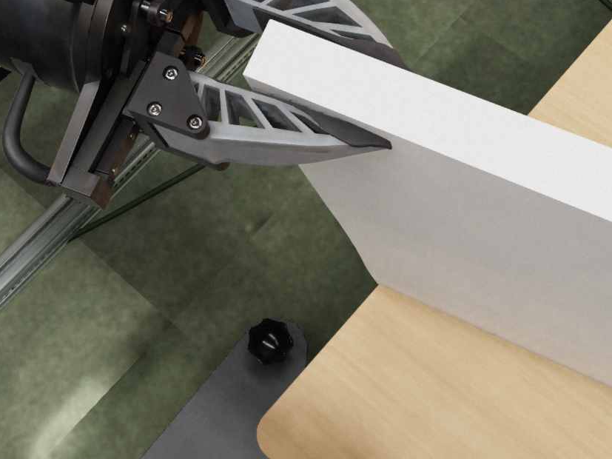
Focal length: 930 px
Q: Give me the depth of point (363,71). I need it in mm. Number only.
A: 333
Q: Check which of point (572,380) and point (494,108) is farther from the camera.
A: point (572,380)
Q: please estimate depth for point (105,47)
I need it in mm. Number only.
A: 338
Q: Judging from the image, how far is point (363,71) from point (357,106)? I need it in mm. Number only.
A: 13
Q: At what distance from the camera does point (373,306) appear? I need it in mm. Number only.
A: 815
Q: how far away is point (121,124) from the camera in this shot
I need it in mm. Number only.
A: 356
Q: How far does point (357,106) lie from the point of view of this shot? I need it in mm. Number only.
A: 331
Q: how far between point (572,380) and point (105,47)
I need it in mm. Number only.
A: 560
